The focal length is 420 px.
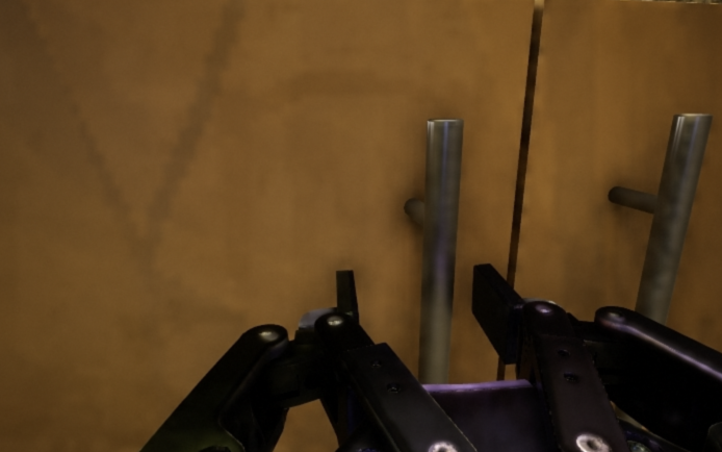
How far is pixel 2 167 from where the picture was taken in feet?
0.468

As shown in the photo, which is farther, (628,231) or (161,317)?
(628,231)

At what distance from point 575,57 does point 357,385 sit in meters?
0.163

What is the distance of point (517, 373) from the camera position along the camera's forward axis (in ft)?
0.416

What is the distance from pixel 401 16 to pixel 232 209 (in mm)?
96

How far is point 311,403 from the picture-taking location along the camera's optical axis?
0.637 ft

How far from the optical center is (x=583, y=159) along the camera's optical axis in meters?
0.191

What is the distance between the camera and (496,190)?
0.608 ft

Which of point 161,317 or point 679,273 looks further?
point 679,273

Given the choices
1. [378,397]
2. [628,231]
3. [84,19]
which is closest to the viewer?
[378,397]

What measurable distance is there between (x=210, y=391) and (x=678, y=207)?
17.8 centimetres

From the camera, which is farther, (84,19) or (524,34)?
(524,34)

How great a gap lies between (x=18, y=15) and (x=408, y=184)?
0.466ft

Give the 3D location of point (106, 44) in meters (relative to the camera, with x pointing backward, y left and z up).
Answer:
(-0.140, 0.084, 0.060)

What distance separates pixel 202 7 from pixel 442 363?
152mm

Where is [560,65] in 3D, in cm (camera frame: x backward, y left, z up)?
(-17.6, -8.2, 6.6)

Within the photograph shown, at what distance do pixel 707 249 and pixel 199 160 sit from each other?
25.2 cm

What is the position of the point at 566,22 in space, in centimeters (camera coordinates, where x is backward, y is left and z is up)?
(-17.2, -8.3, 8.2)

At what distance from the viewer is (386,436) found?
7.6cm

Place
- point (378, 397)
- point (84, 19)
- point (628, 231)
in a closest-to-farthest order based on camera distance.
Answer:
point (378, 397) < point (84, 19) < point (628, 231)

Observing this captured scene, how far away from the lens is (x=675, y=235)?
6.62 inches

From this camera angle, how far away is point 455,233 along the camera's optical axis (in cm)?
14.7

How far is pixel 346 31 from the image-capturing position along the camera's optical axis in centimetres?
15.5
